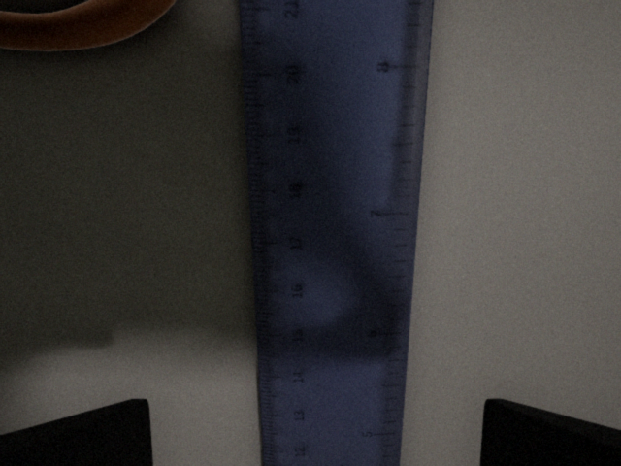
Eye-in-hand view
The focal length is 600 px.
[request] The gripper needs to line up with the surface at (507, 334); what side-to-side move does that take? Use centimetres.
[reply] right: 3.9 cm
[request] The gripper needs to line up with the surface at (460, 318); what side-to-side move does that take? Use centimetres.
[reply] right: 2.9 cm
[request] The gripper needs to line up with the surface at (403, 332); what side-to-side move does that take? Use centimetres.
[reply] right: 1.7 cm
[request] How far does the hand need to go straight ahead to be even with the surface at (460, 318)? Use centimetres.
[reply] 2.5 cm
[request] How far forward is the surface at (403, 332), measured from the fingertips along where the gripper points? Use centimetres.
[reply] 2.4 cm
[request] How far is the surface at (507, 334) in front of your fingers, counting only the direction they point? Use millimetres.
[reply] 26 mm
